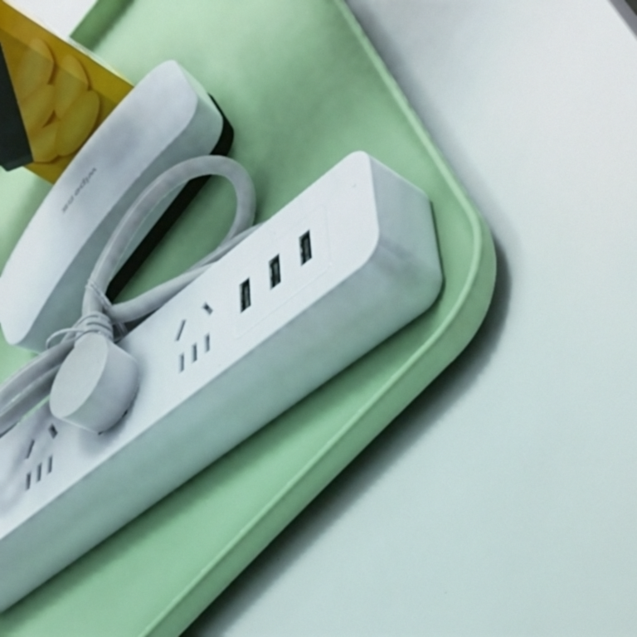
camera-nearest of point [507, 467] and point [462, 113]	point [507, 467]
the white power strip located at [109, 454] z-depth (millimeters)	495
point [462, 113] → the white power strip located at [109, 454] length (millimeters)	162
